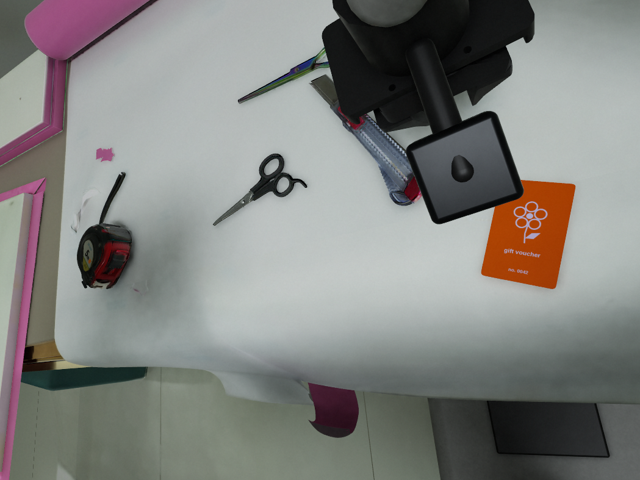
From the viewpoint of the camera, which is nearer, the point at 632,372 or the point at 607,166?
the point at 607,166

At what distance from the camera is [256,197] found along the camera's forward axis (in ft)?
1.548

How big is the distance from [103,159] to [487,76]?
0.601 metres

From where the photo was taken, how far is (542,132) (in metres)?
0.353

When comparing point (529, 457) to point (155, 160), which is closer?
point (155, 160)

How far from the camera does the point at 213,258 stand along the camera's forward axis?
19.35 inches

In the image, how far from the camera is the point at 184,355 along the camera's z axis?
538mm

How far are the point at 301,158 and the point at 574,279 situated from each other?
28.5cm

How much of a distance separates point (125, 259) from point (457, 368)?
447mm

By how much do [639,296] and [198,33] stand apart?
60.6 centimetres

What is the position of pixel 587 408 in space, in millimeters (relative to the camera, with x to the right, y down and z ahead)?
(530, 336, 835)

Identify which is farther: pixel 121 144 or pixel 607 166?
pixel 121 144

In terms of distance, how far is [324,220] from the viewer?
43.2 cm

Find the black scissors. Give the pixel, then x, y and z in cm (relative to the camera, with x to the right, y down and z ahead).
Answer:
[264, 183], at (-6.6, -6.7, 47.1)

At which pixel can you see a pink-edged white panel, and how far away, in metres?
[57, 107], 0.711 metres

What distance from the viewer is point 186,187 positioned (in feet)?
1.761

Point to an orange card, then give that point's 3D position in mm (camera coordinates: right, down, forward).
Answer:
(517, 249), at (162, 8, 343)

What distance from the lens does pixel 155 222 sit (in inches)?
21.71

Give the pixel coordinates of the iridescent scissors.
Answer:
(310, 65)

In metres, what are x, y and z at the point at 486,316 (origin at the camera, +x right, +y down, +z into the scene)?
(0.145, 0.067, 0.362)

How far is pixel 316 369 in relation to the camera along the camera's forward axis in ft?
1.714
